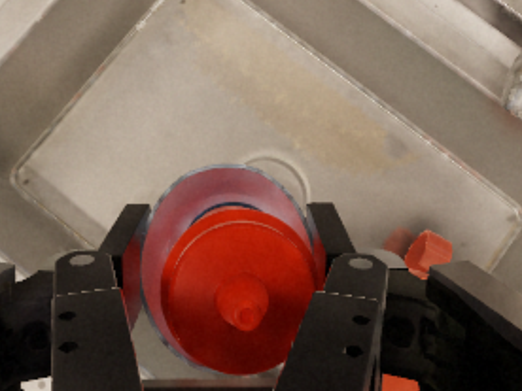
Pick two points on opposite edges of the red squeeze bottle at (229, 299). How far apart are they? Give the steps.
Physical size: about 3.4 cm
Endpoints: (199, 362), (271, 215)
Size in the image = sqrt((271 - 199)^2 + (362 - 215)^2) = 164 px
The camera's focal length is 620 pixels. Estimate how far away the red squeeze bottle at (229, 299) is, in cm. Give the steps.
Depth = focal length * physical size / size in the image = 620 * 3.4 / 164 = 12.9 cm
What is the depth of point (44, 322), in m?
0.122
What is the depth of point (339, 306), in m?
0.100
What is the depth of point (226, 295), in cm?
11.8
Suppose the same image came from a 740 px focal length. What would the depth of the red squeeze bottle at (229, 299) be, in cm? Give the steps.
Depth = focal length * physical size / size in the image = 740 * 3.4 / 164 = 15.3 cm
